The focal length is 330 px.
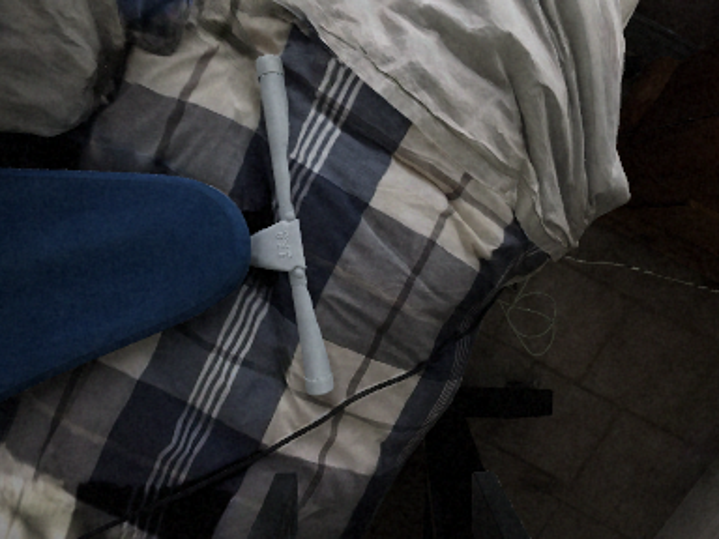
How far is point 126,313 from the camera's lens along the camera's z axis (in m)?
0.340

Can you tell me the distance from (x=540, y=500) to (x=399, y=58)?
1317 millimetres

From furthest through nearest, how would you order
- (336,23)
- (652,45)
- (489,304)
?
1. (652,45)
2. (489,304)
3. (336,23)

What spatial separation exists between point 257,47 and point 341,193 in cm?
18.6

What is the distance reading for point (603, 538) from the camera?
1034mm

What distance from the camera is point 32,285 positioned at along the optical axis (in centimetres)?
34.5

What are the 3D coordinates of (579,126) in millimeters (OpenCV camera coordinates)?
(227, -148, 331)

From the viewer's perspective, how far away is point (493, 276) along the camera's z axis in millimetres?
400

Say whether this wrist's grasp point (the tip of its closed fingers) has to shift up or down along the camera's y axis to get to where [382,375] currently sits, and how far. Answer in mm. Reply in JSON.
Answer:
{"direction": "down", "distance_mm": 47}

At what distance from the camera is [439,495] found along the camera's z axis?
1.837 feet

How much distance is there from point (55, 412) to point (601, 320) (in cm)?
122.3

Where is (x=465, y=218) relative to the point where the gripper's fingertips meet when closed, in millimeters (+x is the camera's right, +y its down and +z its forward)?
(107, -134, 237)

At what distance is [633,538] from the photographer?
1023 mm

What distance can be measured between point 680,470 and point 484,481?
1415 millimetres

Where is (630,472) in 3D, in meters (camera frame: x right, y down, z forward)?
(0.852, 0.636, 1.003)

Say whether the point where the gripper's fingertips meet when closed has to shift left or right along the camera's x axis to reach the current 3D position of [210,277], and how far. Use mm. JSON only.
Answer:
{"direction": "left", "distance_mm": 153}

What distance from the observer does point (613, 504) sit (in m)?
1.019

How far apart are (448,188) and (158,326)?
0.329 m

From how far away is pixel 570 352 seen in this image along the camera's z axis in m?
0.985

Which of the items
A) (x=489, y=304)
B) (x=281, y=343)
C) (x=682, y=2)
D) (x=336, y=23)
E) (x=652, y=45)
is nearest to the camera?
(x=336, y=23)

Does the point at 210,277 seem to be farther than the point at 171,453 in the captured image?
No

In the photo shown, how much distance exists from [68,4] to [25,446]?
1.629ft

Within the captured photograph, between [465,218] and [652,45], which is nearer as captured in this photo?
[465,218]

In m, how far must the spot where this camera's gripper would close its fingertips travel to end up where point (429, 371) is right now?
0.309

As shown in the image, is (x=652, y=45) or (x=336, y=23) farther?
(x=652, y=45)

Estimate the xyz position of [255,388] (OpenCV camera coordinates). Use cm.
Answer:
(-11.8, 13.6, 38.5)

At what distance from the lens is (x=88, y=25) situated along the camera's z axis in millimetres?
309
